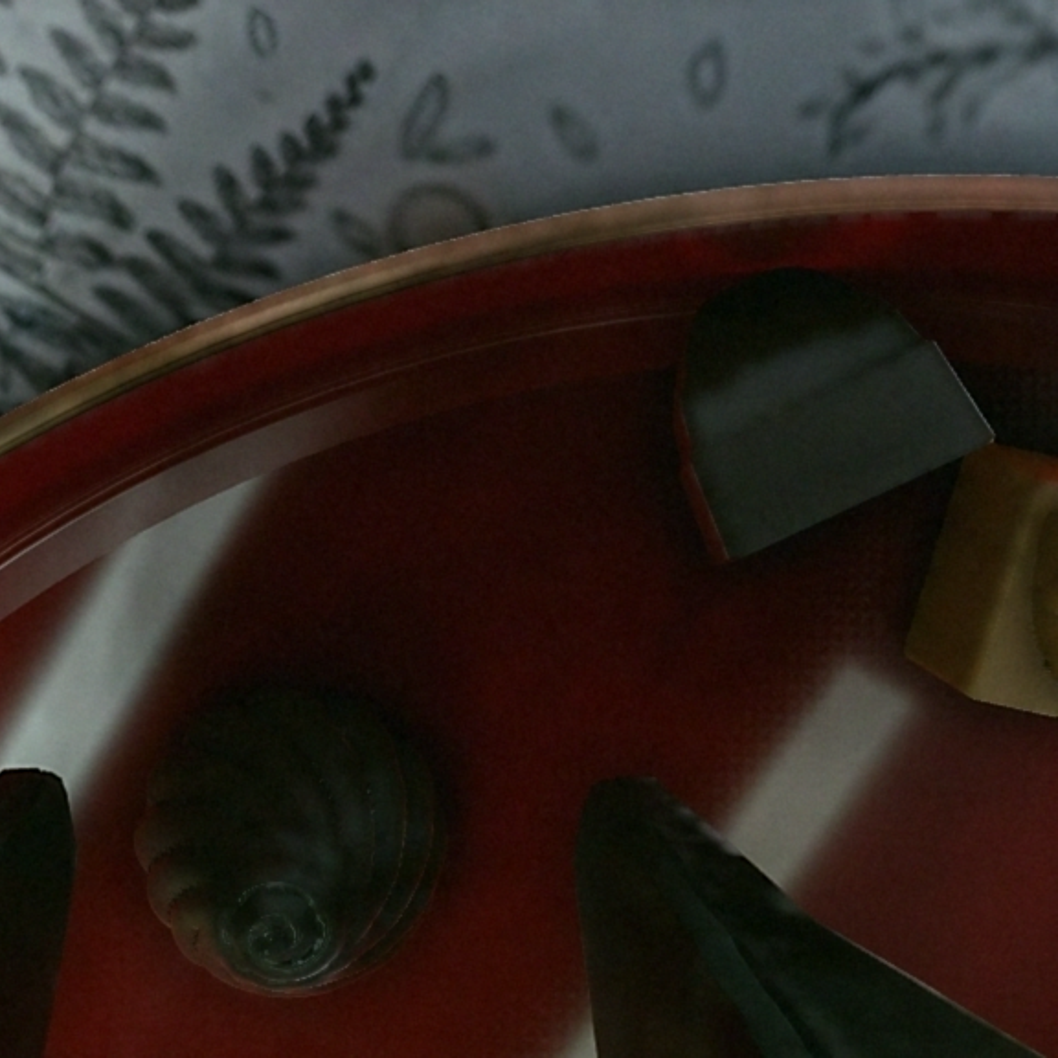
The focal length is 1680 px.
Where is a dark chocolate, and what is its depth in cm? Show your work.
Pixel: (267, 832)
Opposite edges: (147, 891), (433, 795)
Span in pixels = sqrt((433 - 147)^2 + (891 - 795)^2) = 302 px
Physical span ≈ 2.8 cm
Depth = focal length * physical span / span in pixels = 1680 * 2.8 / 302 = 15.6 cm
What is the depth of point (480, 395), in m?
0.154
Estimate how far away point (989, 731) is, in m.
0.161
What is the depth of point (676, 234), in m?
0.126
